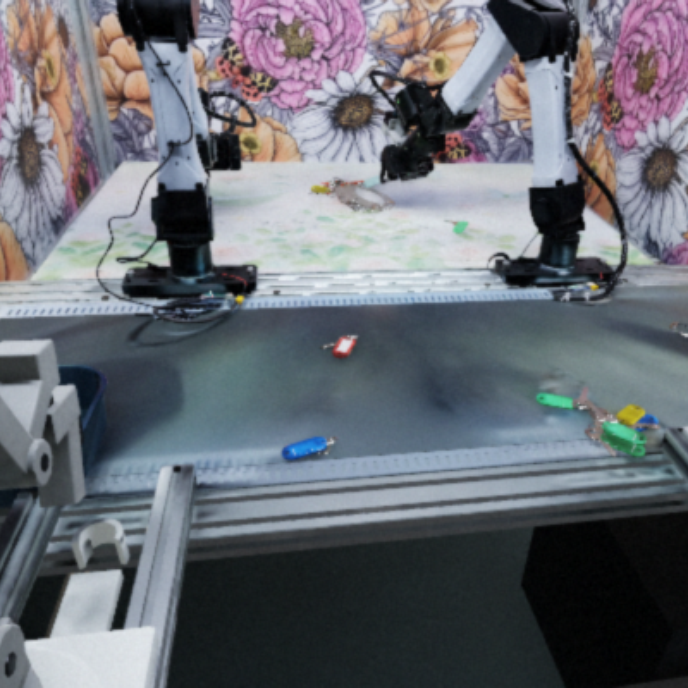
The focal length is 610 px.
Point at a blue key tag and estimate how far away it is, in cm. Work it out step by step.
Pixel: (301, 446)
Endpoints: (282, 452), (333, 443)
Apparent size = sqrt((333 - 282)**2 + (452 - 443)**2) = 52 px
True size ~ 5.5 cm
Depth = focal length * true size / apparent size = 610 * 5.5 / 52 = 64.5 cm
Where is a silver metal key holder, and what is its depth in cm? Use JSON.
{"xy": [346, 195], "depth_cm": 138.3}
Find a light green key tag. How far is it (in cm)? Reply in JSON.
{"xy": [630, 437], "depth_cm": 69.3}
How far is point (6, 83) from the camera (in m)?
1.051
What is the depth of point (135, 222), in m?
1.207
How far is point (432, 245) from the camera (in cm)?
118.3
